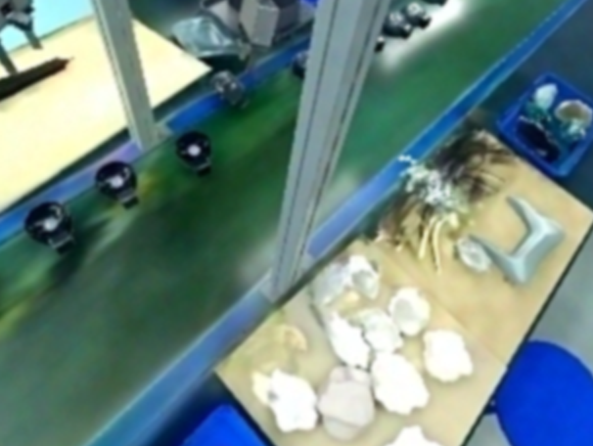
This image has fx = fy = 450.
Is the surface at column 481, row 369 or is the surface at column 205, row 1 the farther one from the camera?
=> The surface at column 205, row 1.
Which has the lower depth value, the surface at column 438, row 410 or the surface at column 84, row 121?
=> The surface at column 438, row 410.
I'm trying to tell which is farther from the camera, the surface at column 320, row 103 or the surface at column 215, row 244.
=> The surface at column 215, row 244.
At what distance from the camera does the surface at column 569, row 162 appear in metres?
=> 1.080 meters.
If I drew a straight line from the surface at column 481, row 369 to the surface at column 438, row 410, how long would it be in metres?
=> 0.116 meters.
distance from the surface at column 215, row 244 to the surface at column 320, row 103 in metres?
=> 0.593 meters.
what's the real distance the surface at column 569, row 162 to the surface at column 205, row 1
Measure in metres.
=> 1.081 meters.
